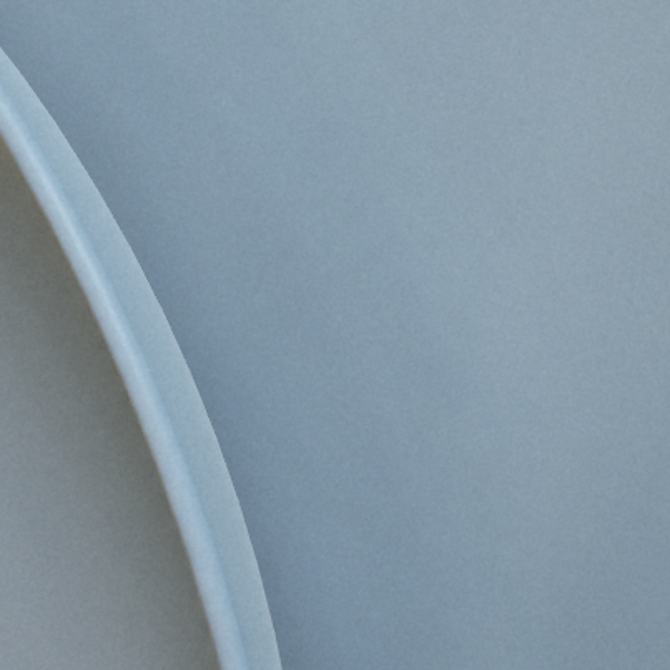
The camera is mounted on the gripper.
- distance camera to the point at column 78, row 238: 9.2 centimetres
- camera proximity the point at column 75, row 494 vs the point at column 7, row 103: the point at column 7, row 103
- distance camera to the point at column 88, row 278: 9.2 centimetres
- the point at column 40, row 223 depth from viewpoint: 12.9 centimetres
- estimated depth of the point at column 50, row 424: 13.9 centimetres
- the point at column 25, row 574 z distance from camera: 14.8 centimetres
